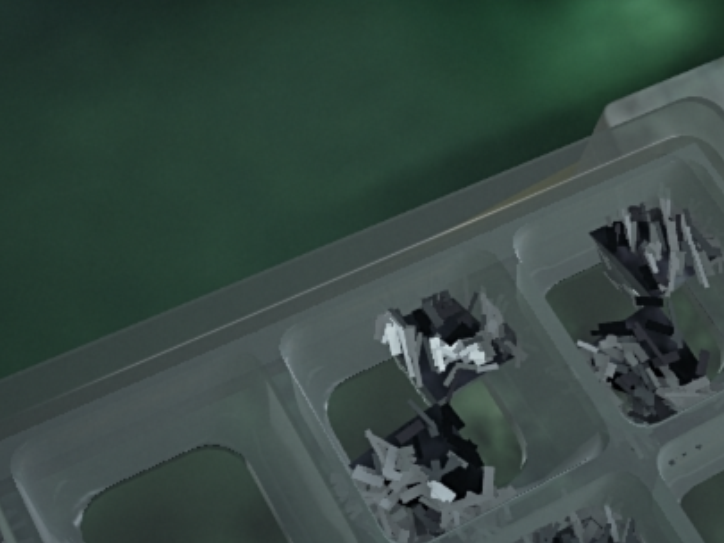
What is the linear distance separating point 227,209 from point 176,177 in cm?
5.5

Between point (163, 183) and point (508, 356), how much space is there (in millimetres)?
720

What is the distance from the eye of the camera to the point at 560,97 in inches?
52.92

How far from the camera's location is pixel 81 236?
1232mm

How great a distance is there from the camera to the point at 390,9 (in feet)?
4.491

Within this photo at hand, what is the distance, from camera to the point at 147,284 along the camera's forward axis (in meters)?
1.218

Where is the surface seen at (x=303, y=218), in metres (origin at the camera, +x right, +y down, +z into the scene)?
(-0.052, -0.047, 1.260)

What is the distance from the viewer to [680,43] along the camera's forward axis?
1.387 metres

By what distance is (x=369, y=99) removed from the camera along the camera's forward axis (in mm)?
1321

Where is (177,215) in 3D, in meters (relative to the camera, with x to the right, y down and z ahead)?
(-0.160, -0.049, 1.249)

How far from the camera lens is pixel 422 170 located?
1.293 metres

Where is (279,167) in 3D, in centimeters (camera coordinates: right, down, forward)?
(-7.4, -9.4, 128.0)

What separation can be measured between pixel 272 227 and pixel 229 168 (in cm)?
7.0

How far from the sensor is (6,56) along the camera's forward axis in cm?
130.2

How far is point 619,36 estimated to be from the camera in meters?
1.383
